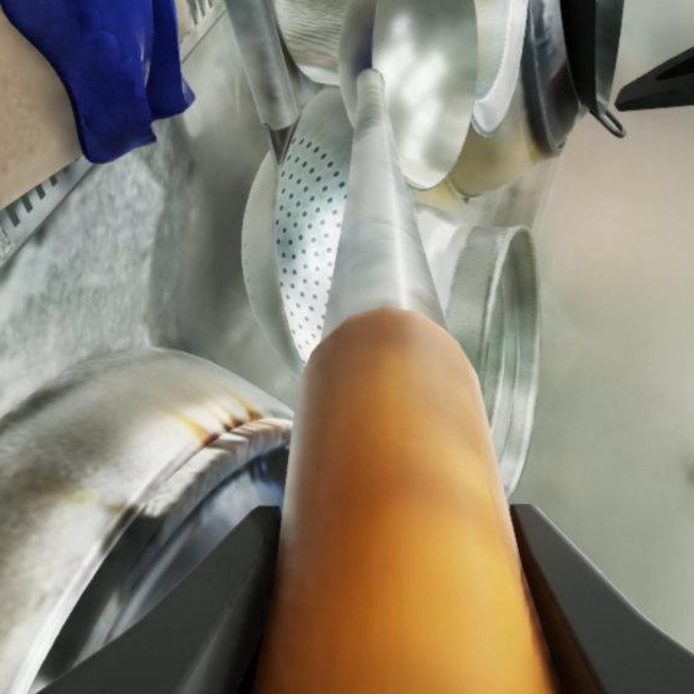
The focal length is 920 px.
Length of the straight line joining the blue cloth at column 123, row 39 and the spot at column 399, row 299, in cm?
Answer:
31.4 cm
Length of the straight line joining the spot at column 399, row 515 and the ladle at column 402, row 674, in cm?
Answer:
2.1 cm
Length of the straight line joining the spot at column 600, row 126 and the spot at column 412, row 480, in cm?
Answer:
190.8 cm
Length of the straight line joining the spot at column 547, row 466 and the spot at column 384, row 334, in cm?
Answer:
123.5 cm
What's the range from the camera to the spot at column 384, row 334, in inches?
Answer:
4.9 in
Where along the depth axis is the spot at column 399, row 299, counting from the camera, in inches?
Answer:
5.6 in
